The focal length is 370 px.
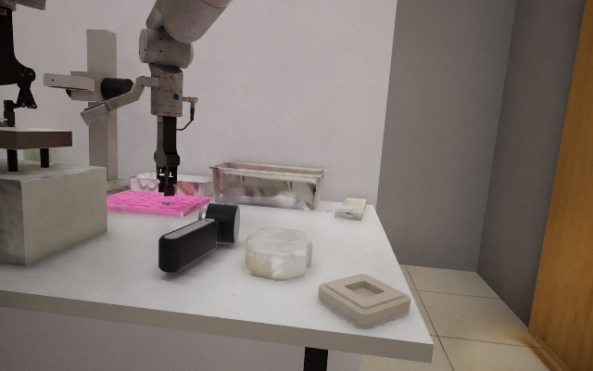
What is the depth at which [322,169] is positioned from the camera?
0.894 m

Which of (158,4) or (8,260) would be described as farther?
(158,4)

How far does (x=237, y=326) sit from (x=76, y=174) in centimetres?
31.2

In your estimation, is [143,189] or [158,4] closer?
[158,4]

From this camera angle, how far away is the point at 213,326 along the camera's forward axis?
0.340 metres

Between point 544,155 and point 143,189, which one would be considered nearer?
point 143,189

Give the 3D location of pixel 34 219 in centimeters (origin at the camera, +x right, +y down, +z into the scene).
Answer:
(-30.0, 3.9, 42.5)

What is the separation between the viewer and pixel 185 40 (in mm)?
622

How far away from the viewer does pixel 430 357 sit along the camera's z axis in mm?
320

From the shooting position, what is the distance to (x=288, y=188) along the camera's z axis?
78.7 cm

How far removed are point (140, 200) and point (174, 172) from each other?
0.104 metres

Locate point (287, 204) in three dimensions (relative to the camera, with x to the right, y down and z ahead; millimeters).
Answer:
(-19, 41, 794)

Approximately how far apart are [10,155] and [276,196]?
0.462 meters

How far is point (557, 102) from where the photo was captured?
180.8cm

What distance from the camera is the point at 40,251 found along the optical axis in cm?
43.7

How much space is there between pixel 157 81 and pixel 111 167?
1.072 ft

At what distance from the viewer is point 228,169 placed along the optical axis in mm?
790
